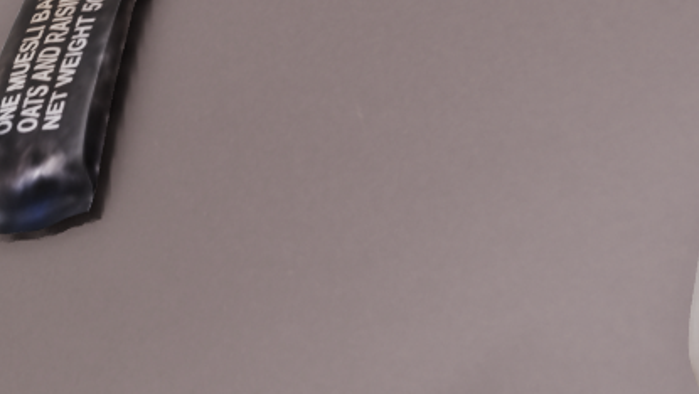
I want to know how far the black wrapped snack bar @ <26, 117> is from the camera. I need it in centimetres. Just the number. 29.1
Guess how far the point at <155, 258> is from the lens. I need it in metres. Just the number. 0.259
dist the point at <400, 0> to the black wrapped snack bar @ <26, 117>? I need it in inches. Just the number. 5.3
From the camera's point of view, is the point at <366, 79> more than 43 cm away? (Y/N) N
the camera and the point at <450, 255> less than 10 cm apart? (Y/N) N
